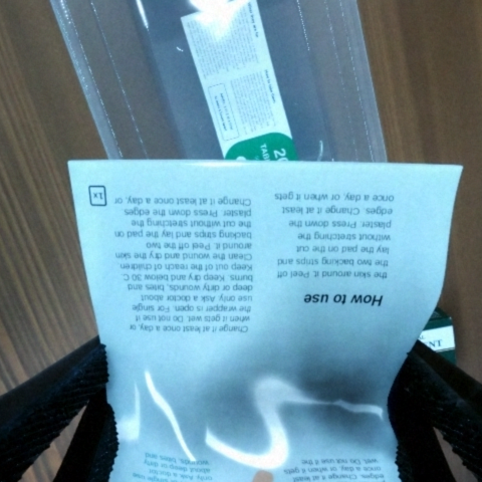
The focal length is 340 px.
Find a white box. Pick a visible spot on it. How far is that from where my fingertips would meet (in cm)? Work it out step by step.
Where the fingertips would meet: at (261, 345), depth ≈ 9.7 cm
White box: at (240, 64), depth ≈ 22.6 cm
Forward = object depth − fingertip depth = 22.6 − 9.7 = 12.9 cm
Right of the fingertips ≈ -2.0 cm
Down from the fingertips ≈ -14.7 cm
Total distance = √(forward² + right² + down²) = √(12.9² + (-2.0)² + (-14.7)²) = 19.7 cm
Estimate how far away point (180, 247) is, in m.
0.07
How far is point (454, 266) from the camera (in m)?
0.28
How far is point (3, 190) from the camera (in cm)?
27.1
